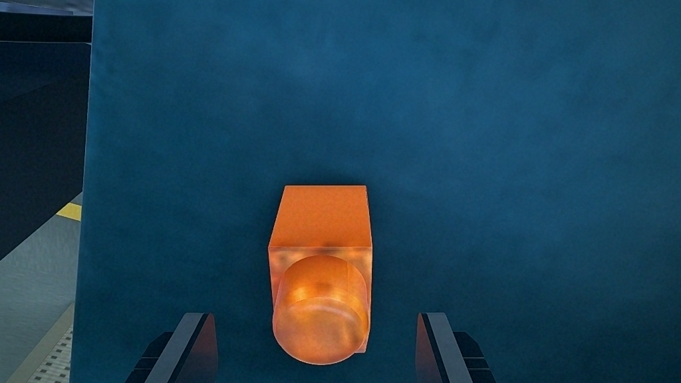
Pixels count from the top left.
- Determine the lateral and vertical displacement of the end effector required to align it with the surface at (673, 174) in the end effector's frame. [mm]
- 125 millimeters right, 36 millimeters up
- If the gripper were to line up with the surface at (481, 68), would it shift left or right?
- right
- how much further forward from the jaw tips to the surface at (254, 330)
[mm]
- roughly 58 millimeters
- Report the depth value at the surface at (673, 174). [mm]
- roughly 161 millimeters
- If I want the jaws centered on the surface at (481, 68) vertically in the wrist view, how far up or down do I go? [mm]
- 73 millimeters up
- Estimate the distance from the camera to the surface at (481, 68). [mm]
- roughly 146 millimeters
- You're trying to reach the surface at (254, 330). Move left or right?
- left
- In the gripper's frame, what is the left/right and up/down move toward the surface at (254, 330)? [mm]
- 30 millimeters left, 37 millimeters down
